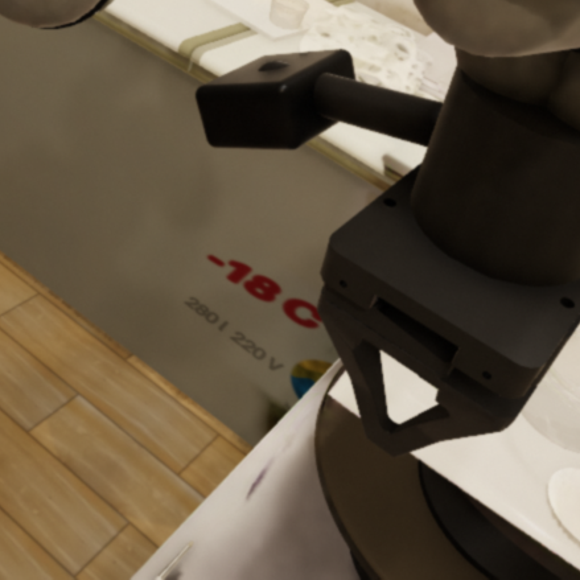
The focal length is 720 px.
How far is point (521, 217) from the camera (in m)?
0.184
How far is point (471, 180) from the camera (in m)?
0.188
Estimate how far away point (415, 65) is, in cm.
132.0
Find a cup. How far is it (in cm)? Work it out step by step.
Position in the image: (290, 9)
Opposite edges: (271, 6), (303, 16)
Size in the image = sqrt((303 - 271)^2 + (16 - 6)^2) = 34 px
Actual size: about 6.5 cm
Depth = focal length * actual size / size in the image = 720 * 6.5 / 34 = 137.6 cm
